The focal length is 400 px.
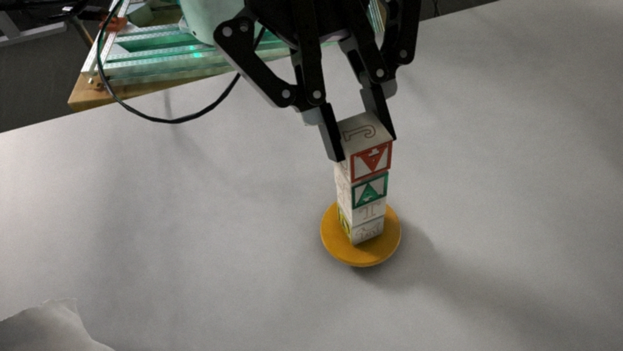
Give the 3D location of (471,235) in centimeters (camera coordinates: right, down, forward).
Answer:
(14.7, 5.5, 36.5)

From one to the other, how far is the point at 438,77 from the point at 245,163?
0.264 meters

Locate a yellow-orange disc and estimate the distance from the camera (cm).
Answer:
(339, 241), 35.2 cm

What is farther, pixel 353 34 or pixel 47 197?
pixel 47 197

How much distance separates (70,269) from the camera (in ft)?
1.264

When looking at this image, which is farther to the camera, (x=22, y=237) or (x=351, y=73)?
(x=351, y=73)

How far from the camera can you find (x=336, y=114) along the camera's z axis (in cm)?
47.9

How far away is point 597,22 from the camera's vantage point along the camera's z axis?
0.538 metres

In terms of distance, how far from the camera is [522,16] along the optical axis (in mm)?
563

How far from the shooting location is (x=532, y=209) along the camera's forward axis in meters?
0.375

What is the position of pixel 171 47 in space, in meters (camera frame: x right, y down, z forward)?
(-0.253, -0.231, 0.720)

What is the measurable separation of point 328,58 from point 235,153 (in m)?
0.198

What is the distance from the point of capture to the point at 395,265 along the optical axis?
1.163 feet

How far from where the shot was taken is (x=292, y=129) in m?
0.471

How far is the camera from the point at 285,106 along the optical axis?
237 millimetres

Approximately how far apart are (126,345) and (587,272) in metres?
0.391

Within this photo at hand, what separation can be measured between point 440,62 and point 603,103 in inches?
7.37

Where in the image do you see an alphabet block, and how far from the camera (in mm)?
[357, 130], 253 mm

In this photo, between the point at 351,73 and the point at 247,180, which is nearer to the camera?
the point at 247,180
